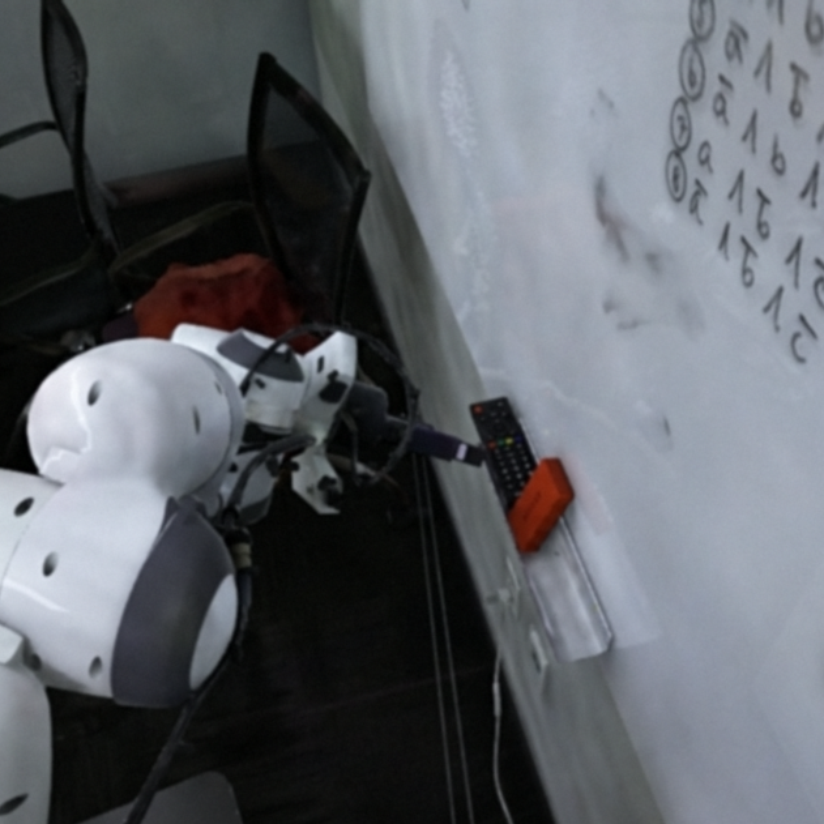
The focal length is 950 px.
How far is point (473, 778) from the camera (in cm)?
188.3
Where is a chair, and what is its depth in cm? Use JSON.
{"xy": [299, 170], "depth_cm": 169.4}
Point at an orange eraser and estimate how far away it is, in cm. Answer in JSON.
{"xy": [547, 509], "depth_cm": 102.2}
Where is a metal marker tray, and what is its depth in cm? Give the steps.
Position in the image: (581, 626)
Edges: (520, 562), (573, 543)
Size in the image = sqrt((573 - 520)**2 + (562 - 543)**2) = 56 px
Real size ~ 6.4 cm
Distance from the camera = focal length * real size / size in the image = 950 * 6.4 / 56 = 108.6 cm
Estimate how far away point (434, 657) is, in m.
2.04
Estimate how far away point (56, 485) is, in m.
0.53
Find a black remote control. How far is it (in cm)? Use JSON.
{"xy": [517, 460], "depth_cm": 113.4}
